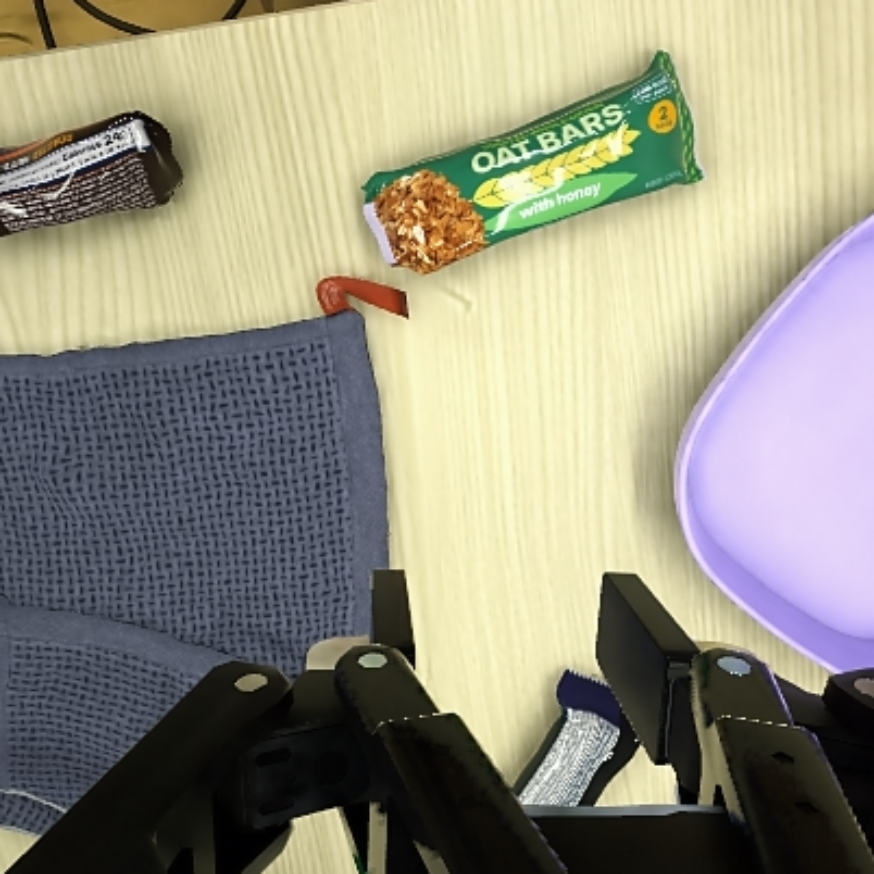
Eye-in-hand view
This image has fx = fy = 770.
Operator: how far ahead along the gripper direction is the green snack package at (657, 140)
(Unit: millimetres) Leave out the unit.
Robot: 145
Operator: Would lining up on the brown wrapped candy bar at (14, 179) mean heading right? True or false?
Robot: false
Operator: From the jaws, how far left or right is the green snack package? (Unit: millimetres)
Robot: 77 to the right
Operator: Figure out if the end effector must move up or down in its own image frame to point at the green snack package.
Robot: up
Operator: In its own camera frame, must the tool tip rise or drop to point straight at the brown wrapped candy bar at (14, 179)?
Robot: up
